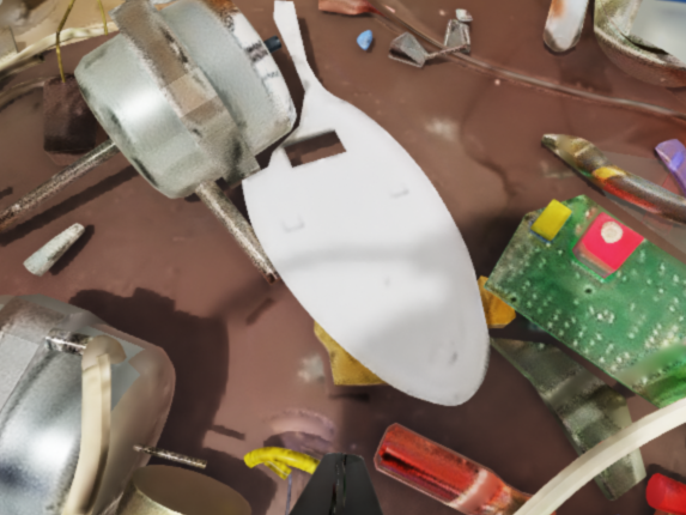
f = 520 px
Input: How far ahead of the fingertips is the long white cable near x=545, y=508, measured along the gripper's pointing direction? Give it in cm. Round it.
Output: 7 cm
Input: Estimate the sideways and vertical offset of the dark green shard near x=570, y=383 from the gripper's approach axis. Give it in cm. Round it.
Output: 11 cm right / 9 cm down
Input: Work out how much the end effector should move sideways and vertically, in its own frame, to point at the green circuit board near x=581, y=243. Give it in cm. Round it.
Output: 11 cm right / 2 cm down
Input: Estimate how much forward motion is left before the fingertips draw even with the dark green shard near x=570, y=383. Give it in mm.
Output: 150 mm
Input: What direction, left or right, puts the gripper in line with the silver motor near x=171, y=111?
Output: left
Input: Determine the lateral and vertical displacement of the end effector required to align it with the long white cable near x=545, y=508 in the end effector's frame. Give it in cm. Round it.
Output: 7 cm right / 8 cm down
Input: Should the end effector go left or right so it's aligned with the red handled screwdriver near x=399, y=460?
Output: right
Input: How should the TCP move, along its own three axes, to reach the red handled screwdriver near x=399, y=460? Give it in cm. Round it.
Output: 2 cm right / 10 cm down / 11 cm forward
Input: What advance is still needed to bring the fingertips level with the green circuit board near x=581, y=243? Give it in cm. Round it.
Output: 17 cm
